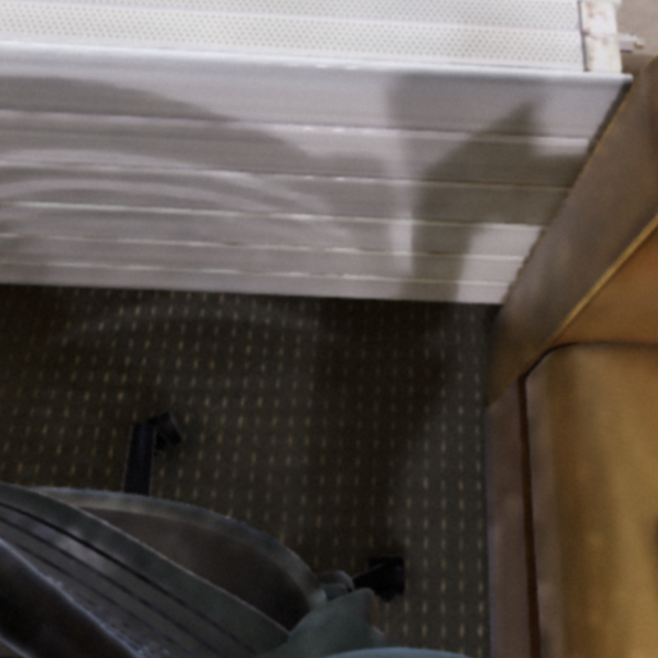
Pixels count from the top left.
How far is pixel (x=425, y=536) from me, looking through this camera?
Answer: Pixel (x=425, y=536) appears at a camera distance of 92.3 cm.
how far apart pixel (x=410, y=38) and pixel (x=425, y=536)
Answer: A string stretched from pixel (x=410, y=38) to pixel (x=425, y=536) would measure 68.7 cm.
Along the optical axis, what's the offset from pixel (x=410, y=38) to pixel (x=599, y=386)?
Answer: Pixel (x=599, y=386) is farther from the camera than pixel (x=410, y=38) by 8.2 cm.
